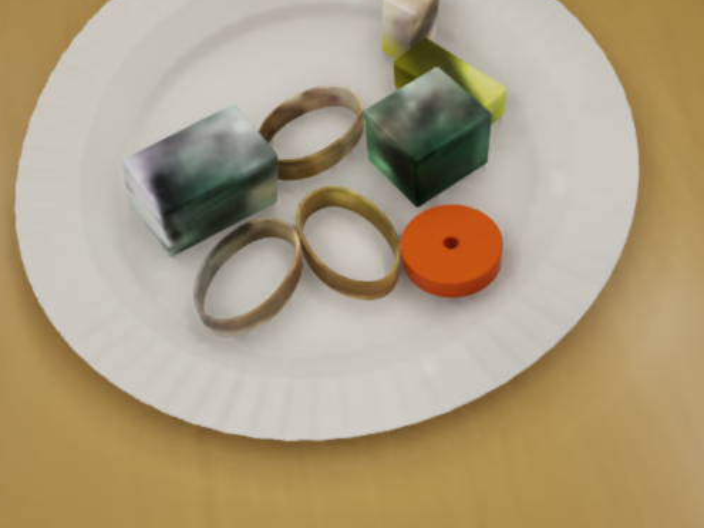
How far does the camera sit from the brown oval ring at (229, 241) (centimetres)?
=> 30.0
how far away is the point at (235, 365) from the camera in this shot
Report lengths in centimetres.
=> 28.0
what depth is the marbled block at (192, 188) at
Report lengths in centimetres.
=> 28.8
